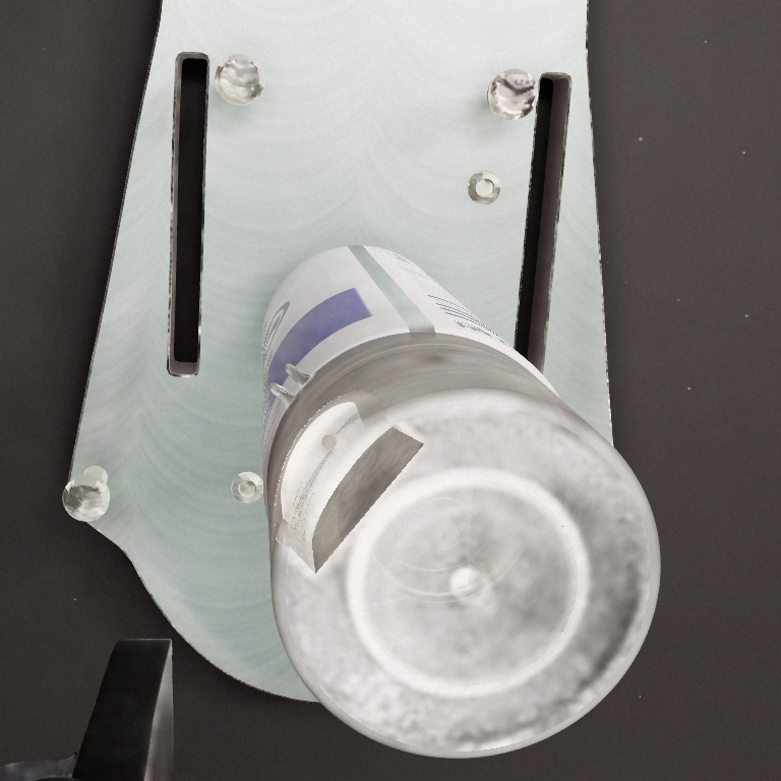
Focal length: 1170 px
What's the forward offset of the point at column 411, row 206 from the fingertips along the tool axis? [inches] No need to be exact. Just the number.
9
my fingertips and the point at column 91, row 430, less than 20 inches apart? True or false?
True
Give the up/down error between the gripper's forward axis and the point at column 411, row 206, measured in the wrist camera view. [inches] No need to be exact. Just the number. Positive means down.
-2
